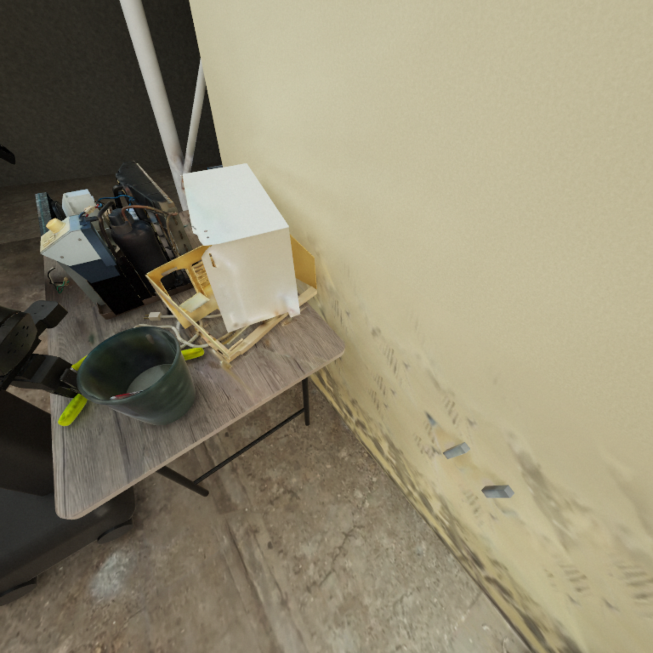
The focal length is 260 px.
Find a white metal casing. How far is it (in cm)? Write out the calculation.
Position in the image: (222, 219)
Edges: (203, 253), (289, 232)
Span in pixels = √((289 − 203)² + (253 − 232)²) = 89 px
Actual span ≈ 19.9 cm
Distance from the camera = focal length × actual span ÷ span in pixels = 260 × 19.9 ÷ 89 = 58.1 cm
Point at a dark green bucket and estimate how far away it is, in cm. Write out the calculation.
Position in the image: (164, 403)
Edges: (124, 414), (159, 327)
Span in pixels = √((159 − 124)² + (414 − 327)²) = 94 px
Actual span ≈ 17.4 cm
Distance from the camera = focal length × actual span ÷ span in pixels = 260 × 17.4 ÷ 94 = 48.1 cm
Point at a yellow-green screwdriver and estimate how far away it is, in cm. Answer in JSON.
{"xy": [65, 421], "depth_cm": 54.7}
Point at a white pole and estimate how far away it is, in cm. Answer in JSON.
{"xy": [173, 156], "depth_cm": 124.4}
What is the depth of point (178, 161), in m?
1.265
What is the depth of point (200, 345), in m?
0.701
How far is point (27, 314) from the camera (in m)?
0.372
